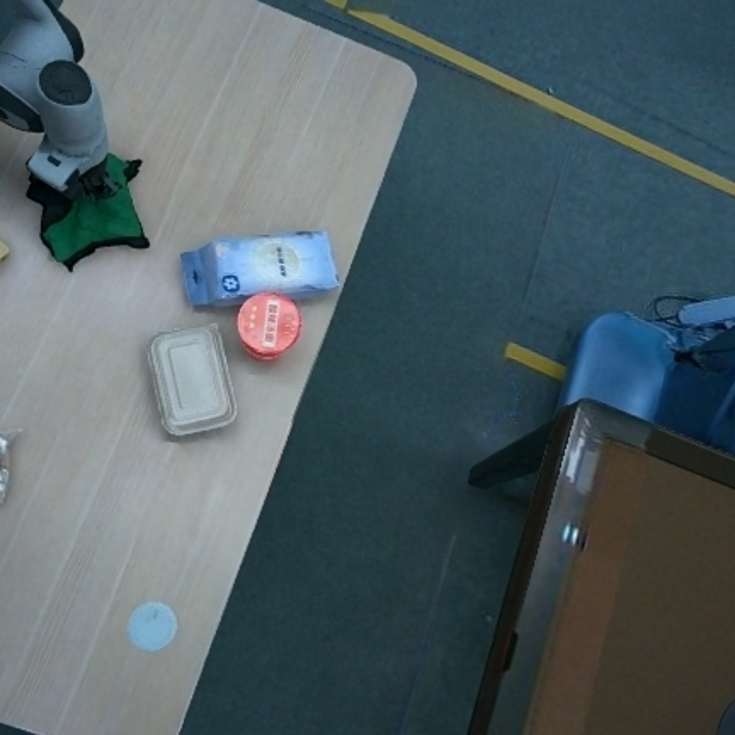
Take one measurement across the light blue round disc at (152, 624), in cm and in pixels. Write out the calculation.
Real size ≈ 8.0 cm
Endpoints: (133, 644), (170, 607)
Apparent size = √((170 - 133)² + (644 - 607)²) = 52 px
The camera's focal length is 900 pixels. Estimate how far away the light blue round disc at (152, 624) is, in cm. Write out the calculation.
Depth = focal length × real size / apparent size = 900 × 8.0 / 52 = 138.5 cm
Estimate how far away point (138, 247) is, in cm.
161.8
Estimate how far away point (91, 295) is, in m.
1.583
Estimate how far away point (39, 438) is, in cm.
149.7
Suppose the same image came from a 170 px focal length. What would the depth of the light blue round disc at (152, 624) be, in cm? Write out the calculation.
Depth = focal length × real size / apparent size = 170 × 8.0 / 52 = 26.2 cm
